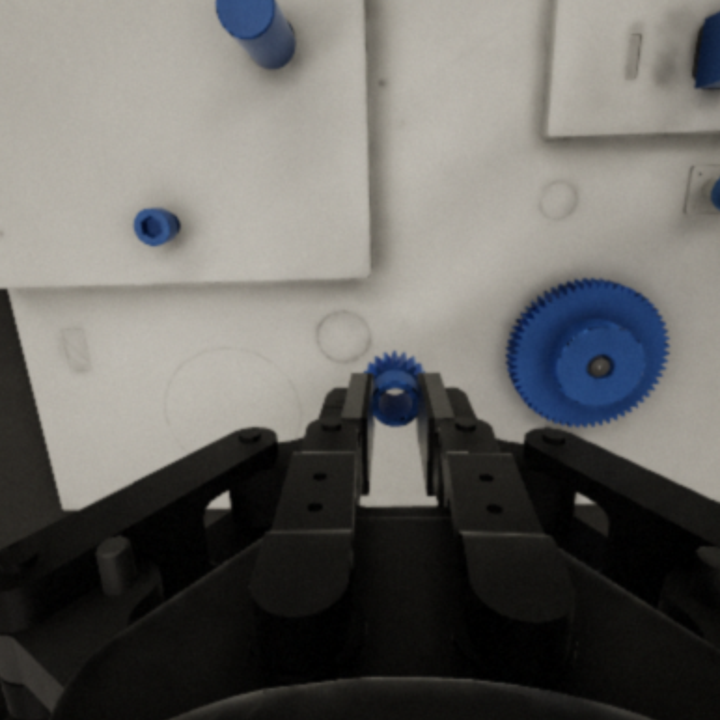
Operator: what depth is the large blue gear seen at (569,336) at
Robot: 194 mm
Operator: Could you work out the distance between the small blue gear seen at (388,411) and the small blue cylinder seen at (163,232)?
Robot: 99 mm
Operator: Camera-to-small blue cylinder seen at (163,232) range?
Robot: 173 mm
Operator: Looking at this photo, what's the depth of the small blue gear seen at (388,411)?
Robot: 164 mm
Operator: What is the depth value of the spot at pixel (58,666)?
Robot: 68 mm
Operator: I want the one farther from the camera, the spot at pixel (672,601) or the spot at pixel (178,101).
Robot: the spot at pixel (178,101)
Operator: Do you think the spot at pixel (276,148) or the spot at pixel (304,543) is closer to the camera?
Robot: the spot at pixel (304,543)
